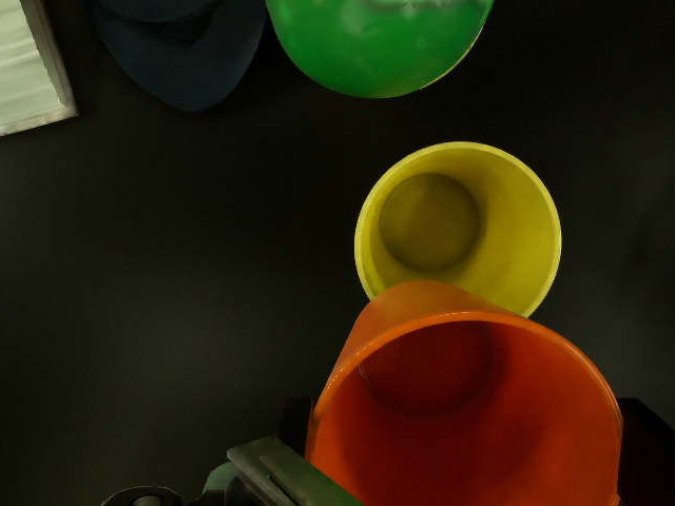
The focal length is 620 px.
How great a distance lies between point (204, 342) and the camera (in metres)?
0.327

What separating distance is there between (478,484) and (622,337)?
0.171m

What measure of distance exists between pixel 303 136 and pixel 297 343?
107mm

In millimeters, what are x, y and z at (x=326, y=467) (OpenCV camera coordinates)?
(-3, 57, 163)

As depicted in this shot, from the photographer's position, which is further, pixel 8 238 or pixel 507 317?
pixel 8 238

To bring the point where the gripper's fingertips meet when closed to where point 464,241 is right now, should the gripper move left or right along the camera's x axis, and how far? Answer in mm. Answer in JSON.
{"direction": "right", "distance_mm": 33}

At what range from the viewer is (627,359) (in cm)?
32.6

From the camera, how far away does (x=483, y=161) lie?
24.7cm

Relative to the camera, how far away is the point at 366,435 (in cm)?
20.5

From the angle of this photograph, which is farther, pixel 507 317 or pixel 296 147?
pixel 296 147

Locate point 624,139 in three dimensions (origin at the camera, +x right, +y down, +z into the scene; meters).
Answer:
(0.143, -0.056, 0.308)

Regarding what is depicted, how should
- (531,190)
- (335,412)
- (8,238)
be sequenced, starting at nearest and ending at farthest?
(335,412) → (531,190) → (8,238)

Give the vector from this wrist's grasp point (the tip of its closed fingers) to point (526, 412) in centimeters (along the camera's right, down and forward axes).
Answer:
(2.9, 0.7, 3.1)

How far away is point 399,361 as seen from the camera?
8.99 inches

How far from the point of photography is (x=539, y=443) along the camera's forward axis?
185mm

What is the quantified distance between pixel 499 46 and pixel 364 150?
8.2 cm

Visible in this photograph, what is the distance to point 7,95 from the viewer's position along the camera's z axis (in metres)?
0.288

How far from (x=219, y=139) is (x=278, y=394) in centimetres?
13.7

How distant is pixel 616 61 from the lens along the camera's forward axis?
0.302 meters

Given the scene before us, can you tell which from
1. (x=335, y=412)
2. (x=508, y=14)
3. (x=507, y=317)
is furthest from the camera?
(x=508, y=14)

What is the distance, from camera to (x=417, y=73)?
0.653ft

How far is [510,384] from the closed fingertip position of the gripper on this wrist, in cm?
5.3

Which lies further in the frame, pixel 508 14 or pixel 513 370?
pixel 508 14

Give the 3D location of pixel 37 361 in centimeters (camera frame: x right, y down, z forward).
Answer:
(-15.9, 5.7, 32.9)

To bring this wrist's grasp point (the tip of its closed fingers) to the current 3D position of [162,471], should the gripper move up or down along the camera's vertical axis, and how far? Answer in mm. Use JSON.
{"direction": "down", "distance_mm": 75}
